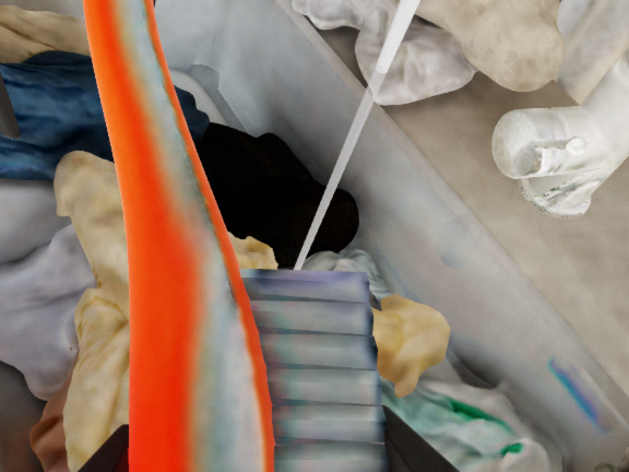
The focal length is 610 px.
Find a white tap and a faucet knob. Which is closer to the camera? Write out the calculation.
White tap: pixel (564, 196), depth: about 38.2 cm
Faucet knob: pixel (531, 141), depth: about 33.6 cm
Compare the depths: 33.6 < 38.2
Closer to the camera: faucet knob
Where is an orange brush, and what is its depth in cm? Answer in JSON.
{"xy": [250, 373], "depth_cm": 9.4}
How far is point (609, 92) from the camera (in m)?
0.332
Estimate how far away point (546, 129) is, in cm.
33.4
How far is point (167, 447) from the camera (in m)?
0.086
